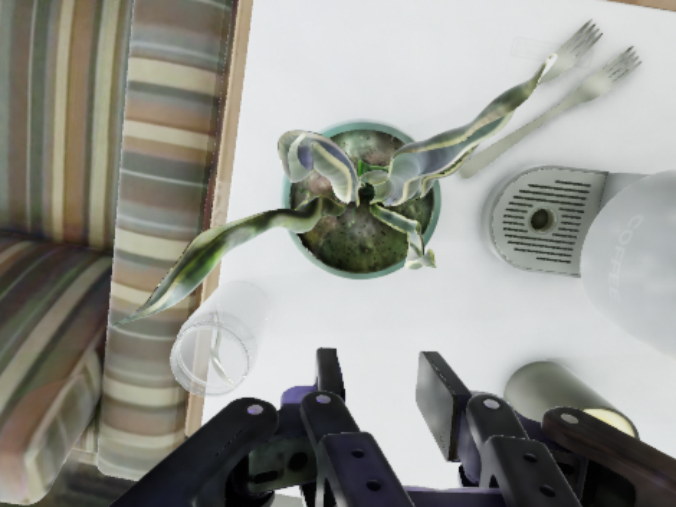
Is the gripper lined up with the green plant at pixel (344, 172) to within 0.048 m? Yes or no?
no
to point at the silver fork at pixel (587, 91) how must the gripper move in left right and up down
right by 0.248 m, up by 0.151 m
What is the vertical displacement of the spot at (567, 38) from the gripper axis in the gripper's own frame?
up by 0.203 m
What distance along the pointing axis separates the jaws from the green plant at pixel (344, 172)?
0.063 m
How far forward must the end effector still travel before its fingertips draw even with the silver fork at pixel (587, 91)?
0.278 m
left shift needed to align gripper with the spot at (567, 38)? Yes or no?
no
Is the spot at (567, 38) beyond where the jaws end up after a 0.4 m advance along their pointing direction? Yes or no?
no
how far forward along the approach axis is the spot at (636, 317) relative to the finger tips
0.062 m
